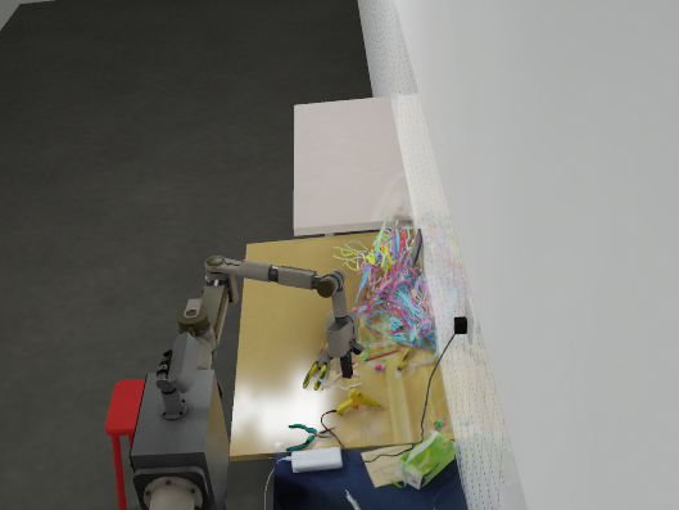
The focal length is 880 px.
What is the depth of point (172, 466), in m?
1.928
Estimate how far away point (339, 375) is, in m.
2.988
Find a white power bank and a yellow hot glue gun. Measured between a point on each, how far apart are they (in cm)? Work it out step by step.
White power bank: at (312, 457), depth ≈ 267.5 cm
Yellow hot glue gun: at (365, 398), depth ≈ 279.9 cm
Offset in the image plane ≈ 24.1 cm
Depth offset = 279.9 - 267.5 = 12.4 cm
Distance = sqrt(offset in the image plane^2 + depth offset^2) = sqrt(24.1^2 + 12.4^2) = 27.1 cm
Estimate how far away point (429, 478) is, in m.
2.571
